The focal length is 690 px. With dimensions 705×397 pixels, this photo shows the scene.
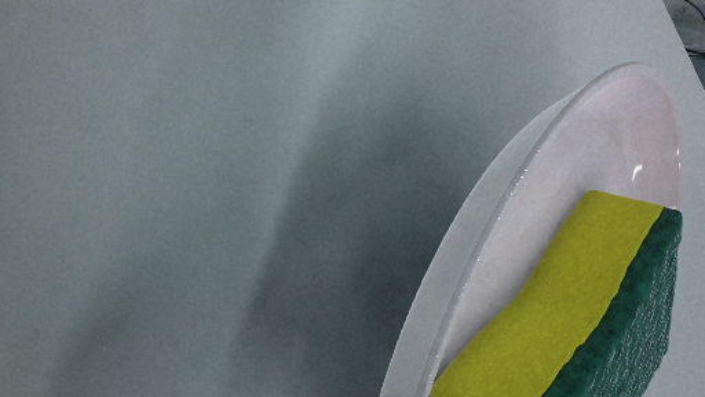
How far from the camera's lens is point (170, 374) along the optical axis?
0.159m

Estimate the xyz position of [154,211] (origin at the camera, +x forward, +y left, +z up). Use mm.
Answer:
(145, 42, -3)

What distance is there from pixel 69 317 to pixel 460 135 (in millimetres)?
141

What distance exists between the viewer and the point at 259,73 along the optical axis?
0.518 ft

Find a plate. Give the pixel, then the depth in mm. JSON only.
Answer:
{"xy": [617, 137], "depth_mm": 214}

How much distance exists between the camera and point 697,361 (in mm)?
666

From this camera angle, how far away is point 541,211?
181 mm

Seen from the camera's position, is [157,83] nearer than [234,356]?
Yes

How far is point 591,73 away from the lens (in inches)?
11.96

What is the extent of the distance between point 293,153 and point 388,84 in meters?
0.040

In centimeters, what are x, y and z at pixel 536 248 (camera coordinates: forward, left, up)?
(18.4, -4.9, -1.3)

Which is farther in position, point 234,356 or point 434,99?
point 434,99

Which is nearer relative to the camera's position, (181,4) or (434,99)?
(181,4)

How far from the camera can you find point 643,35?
0.342 metres

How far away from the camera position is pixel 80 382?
0.141 metres

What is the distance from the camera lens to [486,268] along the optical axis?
0.162 metres

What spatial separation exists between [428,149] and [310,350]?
0.073 meters

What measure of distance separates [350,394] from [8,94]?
141 millimetres
